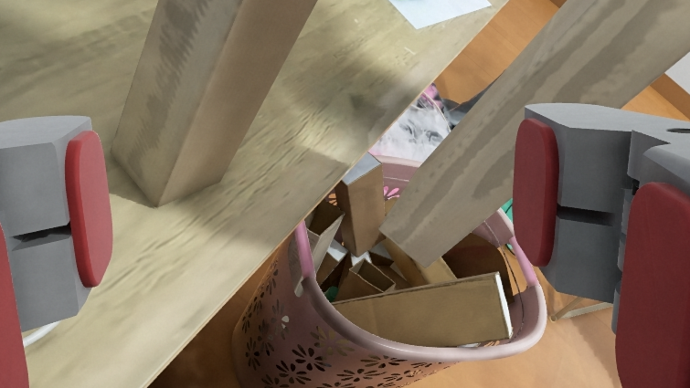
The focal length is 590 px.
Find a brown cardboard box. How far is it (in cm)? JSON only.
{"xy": [222, 82], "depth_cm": 32.4}
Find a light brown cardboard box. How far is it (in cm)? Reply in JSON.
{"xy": [640, 17], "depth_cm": 28.6}
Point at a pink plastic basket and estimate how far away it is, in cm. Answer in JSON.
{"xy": [327, 319], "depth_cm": 80.9}
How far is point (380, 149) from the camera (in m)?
1.529
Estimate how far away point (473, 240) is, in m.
1.174
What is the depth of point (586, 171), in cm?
11.3
